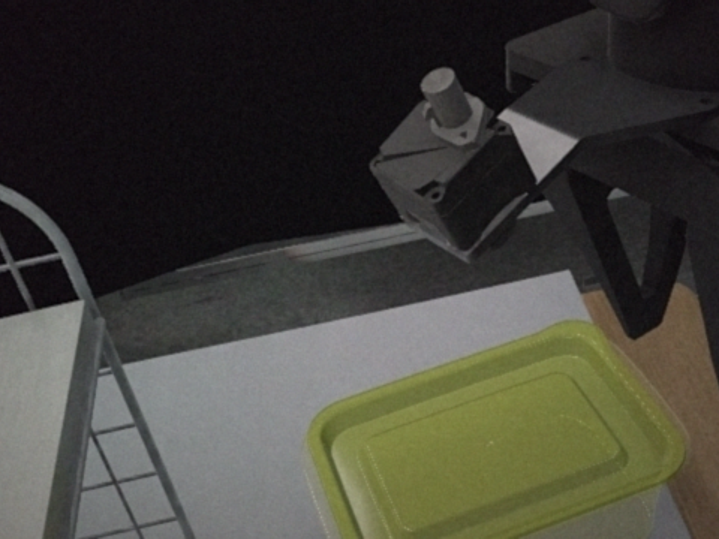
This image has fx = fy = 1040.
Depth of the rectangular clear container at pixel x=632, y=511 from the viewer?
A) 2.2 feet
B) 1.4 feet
B) 1.4 feet
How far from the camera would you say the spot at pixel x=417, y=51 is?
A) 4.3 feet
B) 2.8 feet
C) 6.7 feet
A) 4.3 feet
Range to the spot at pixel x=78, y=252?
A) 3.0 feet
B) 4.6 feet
B) 4.6 feet
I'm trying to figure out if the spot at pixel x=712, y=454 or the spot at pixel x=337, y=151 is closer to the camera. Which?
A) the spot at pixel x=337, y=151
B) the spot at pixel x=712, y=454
B) the spot at pixel x=712, y=454
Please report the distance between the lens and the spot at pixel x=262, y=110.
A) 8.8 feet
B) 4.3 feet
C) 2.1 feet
B) 4.3 feet
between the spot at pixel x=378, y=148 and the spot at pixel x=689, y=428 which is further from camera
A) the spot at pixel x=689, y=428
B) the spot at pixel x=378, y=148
B) the spot at pixel x=378, y=148
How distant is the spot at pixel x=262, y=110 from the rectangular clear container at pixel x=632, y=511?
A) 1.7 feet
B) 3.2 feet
B) 3.2 feet
